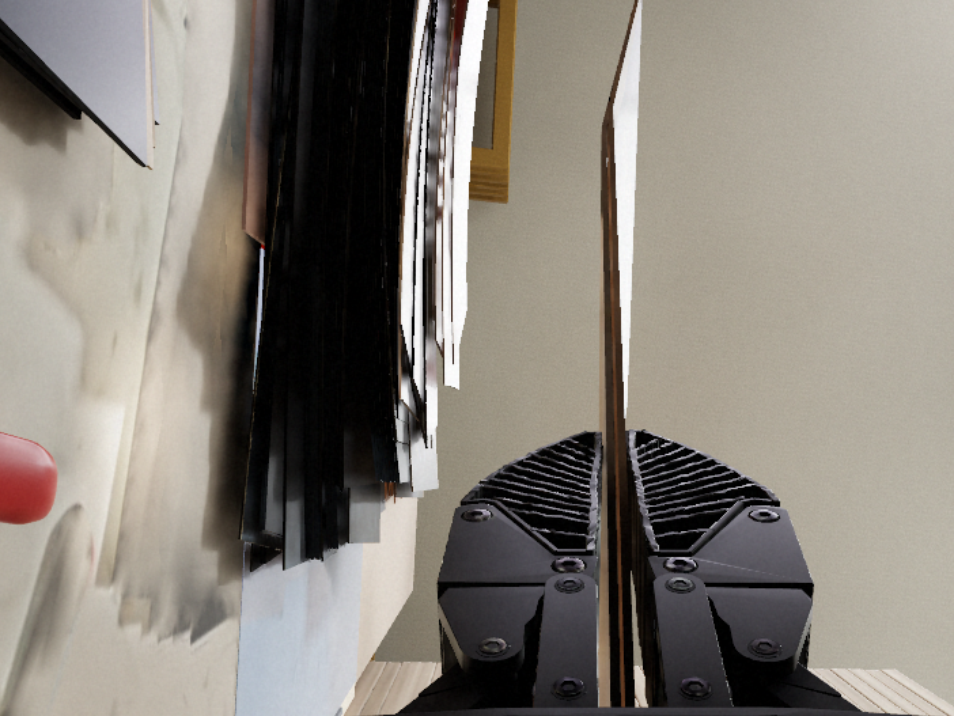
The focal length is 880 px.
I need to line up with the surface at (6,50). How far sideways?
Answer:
Left: 22.9 cm.
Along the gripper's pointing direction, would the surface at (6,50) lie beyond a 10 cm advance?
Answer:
Yes.
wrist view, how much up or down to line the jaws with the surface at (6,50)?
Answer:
Up: 10.7 cm.
